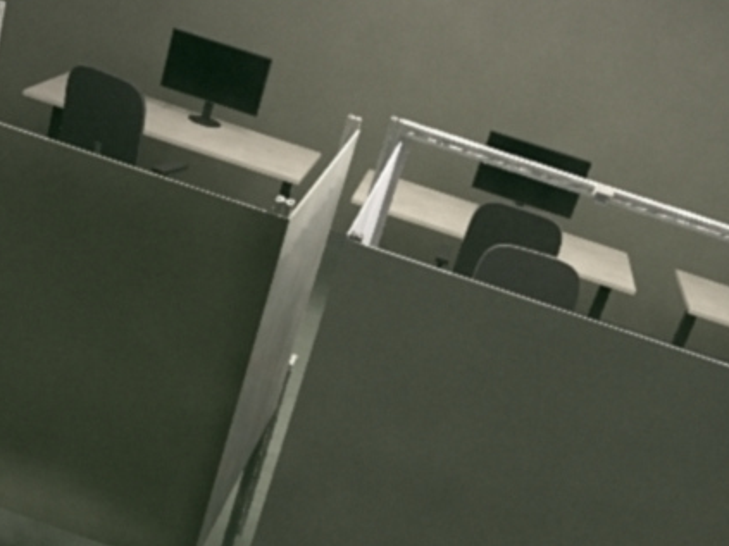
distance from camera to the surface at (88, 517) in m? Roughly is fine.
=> It's about 3.0 m away.
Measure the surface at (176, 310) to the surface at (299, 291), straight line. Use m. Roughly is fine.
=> They're about 0.7 m apart.
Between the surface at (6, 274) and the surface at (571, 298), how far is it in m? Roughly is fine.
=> Around 2.9 m.
